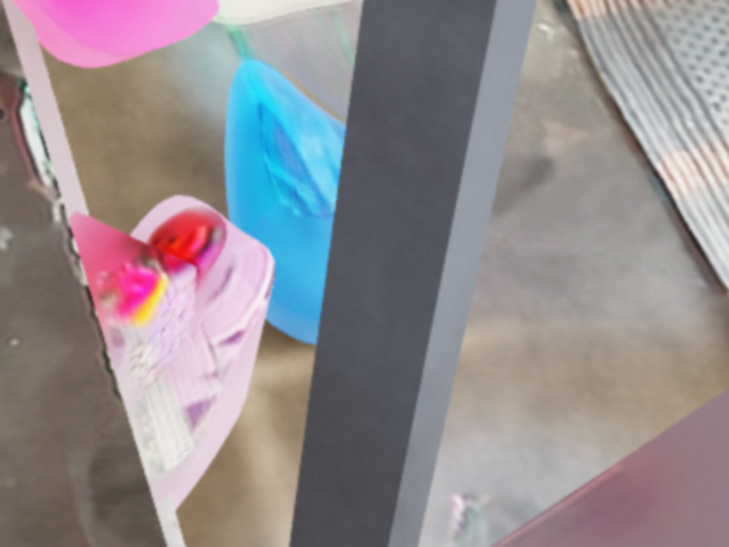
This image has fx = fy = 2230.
Point [655, 154] has a depth from the camera of 152.2 cm.
Point [388, 493] has a depth from the camera of 86.2 cm.
Point [449, 67] has a depth from the camera of 68.7 cm.
Point [406, 277] has a depth from the camera of 76.7 cm.
Point [164, 255] has a depth from the camera of 62.1 cm.
Point [112, 309] has a depth from the camera of 60.7 cm.
